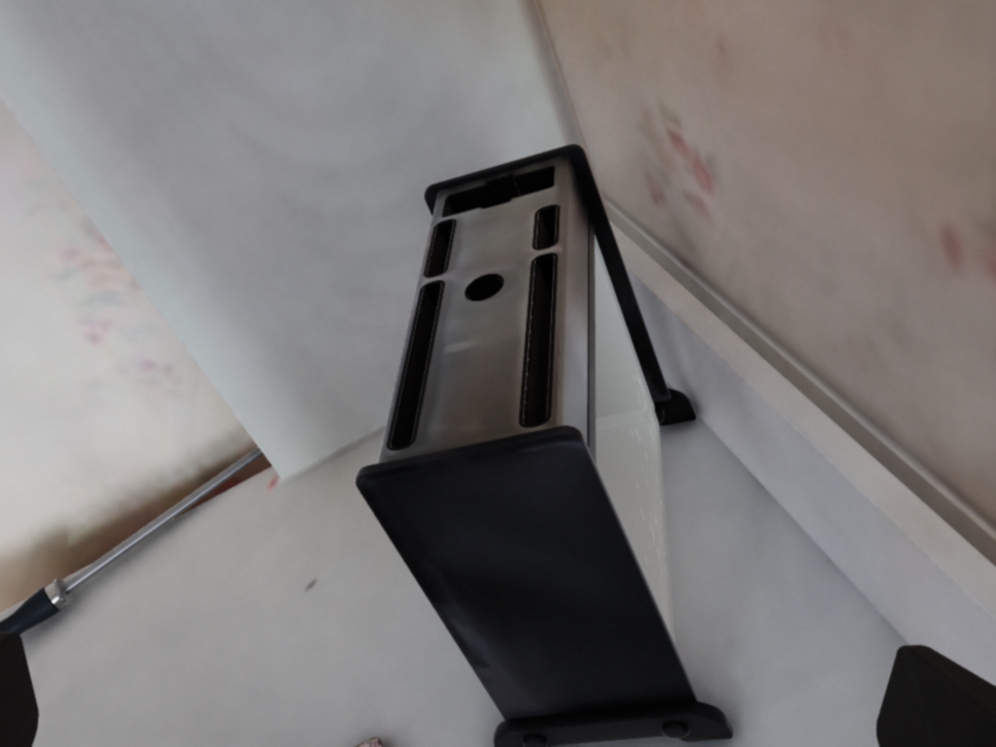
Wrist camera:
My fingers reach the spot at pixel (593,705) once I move six centimetres to the right, twenty-six centimetres down and twenty-four centimetres forward.
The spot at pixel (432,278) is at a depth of forty-three centimetres.
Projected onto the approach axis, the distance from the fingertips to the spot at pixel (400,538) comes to twenty-two centimetres.
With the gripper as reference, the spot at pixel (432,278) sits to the left.
